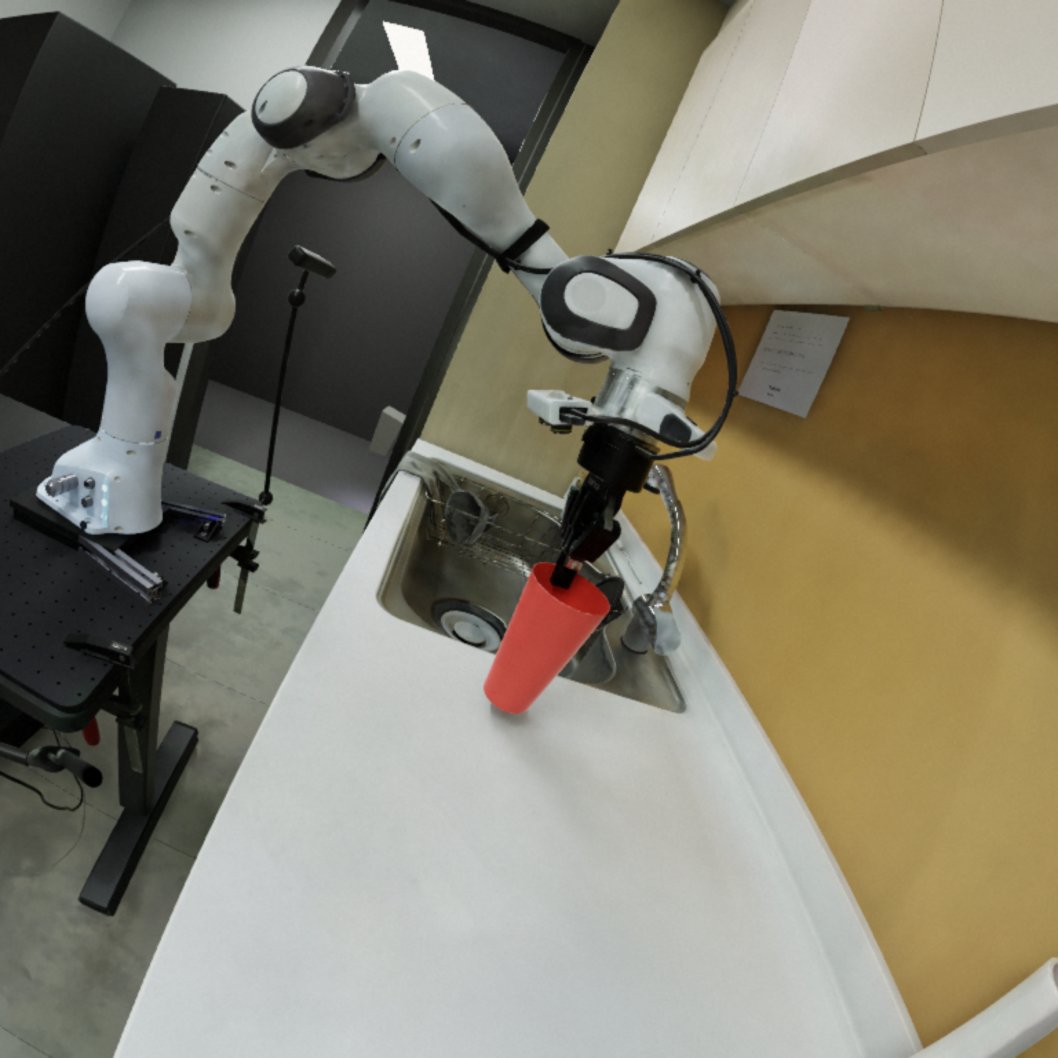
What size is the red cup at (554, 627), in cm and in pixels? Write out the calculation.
Physical size ~ 16.5 cm
Opposite edges: (518, 713), (577, 573)
Size in pixels = sqrt((577 - 518)**2 + (713 - 573)**2) = 152 px
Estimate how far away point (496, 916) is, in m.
0.350
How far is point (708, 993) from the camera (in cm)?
31.6
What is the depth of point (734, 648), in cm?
81.1
